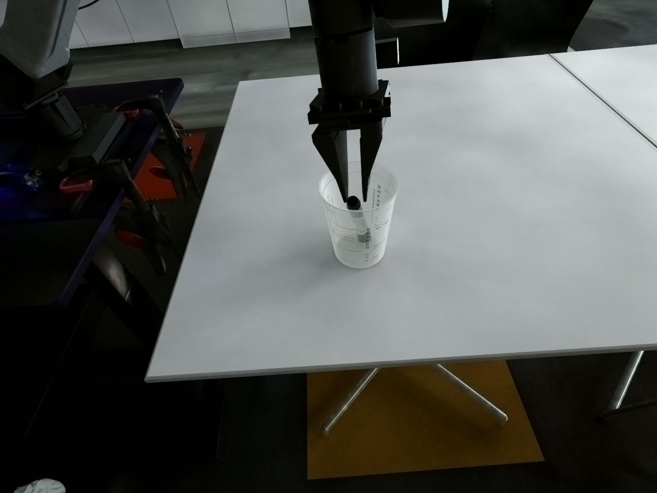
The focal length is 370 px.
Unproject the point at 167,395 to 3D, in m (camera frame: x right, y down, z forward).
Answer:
(-0.496, 0.458, 1.138)

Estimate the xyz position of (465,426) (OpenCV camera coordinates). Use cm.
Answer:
(37.8, 49.4, 101.1)

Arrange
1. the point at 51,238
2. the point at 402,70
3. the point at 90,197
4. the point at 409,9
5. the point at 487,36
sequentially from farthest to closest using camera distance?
the point at 487,36 → the point at 402,70 → the point at 90,197 → the point at 51,238 → the point at 409,9

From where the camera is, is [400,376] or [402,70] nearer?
[402,70]

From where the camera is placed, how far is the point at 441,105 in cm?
76.1

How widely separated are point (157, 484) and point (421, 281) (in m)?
0.963

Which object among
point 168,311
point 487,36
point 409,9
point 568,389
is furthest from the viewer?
point 487,36

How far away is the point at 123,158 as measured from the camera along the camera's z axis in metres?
0.616

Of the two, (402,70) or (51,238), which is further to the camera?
(402,70)

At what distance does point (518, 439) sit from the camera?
97.8 cm

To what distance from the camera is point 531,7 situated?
55.28 inches

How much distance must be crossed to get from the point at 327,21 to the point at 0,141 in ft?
2.177

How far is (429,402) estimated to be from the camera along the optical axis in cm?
105.9

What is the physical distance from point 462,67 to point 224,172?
2.047 ft

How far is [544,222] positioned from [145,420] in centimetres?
116.0

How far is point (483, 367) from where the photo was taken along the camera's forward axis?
111.6cm

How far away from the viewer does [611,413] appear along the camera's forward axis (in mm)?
954

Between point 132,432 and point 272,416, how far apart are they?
40.9cm

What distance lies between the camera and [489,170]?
0.602m

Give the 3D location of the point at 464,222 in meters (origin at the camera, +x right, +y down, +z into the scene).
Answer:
(0.196, -0.035, 0.527)

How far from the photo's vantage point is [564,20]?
4.689 feet

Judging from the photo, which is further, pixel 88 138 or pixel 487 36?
pixel 487 36

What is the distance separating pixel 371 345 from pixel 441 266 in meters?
0.146
